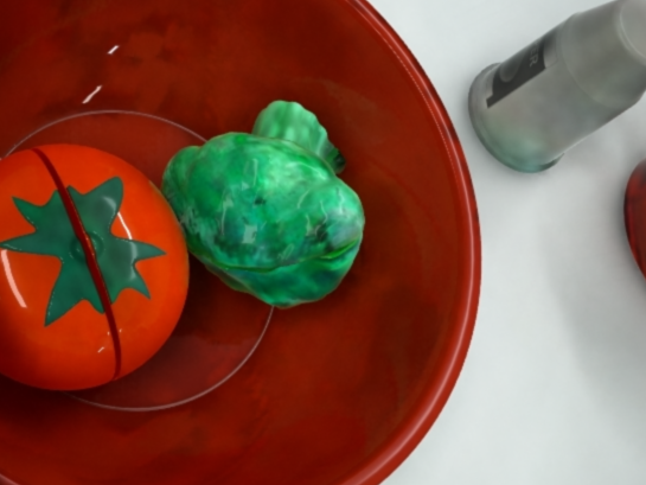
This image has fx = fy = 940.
point (601, 384) ↔ the grey shaker @ (522, 104) distance: 0.107 m
point (640, 345) depth value: 0.362 m
d(the green broccoli toy @ (258, 284), point (138, 30)): 0.082 m
distance from camera to the green broccoli toy @ (258, 284): 0.246 m
point (253, 99) z-depth: 0.282 m
point (643, 253) distance from point (154, 190): 0.218 m
straight-line distance point (29, 45) to point (640, 345): 0.248 m
